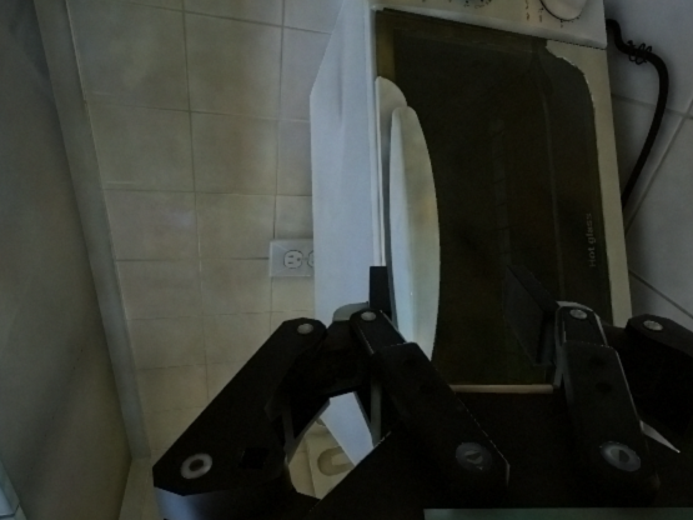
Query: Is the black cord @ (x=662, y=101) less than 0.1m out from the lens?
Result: nope
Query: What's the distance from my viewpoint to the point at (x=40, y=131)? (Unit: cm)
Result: 46.9cm
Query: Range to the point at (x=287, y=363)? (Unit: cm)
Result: 10.4cm
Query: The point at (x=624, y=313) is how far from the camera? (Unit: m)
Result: 0.266m
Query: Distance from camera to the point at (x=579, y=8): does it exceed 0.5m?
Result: nope
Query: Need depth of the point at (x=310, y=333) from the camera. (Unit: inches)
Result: 4.6in
